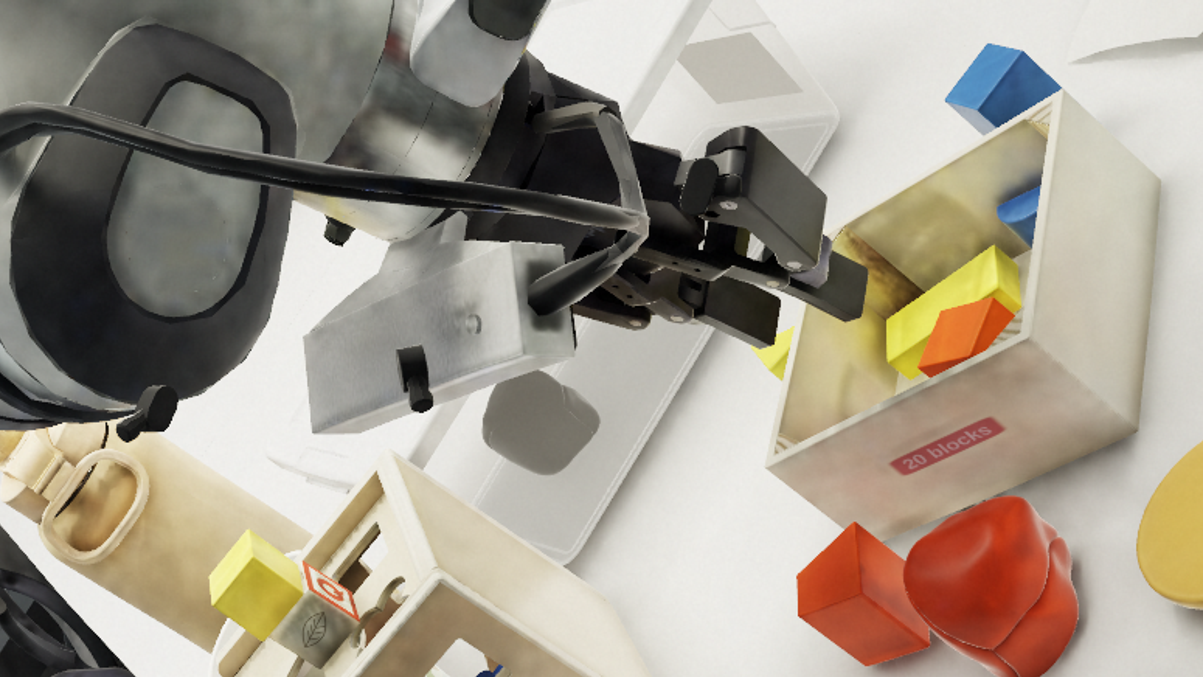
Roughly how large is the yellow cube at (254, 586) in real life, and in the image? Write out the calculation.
Physical size ≈ 3.9 cm
Endpoints: (230, 619), (280, 552)
Size in pixels = √((280 − 230)² + (619 − 552)²) = 84 px
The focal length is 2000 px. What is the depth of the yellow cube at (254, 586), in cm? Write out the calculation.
Depth = focal length × physical size ÷ size in pixels = 2000 × 3.9 ÷ 84 = 92.9 cm
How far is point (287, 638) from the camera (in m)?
0.883
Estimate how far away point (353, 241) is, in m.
1.631
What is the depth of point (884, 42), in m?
1.059
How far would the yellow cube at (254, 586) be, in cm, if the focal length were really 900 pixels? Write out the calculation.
Depth = focal length × physical size ÷ size in pixels = 900 × 3.9 ÷ 84 = 41.8 cm
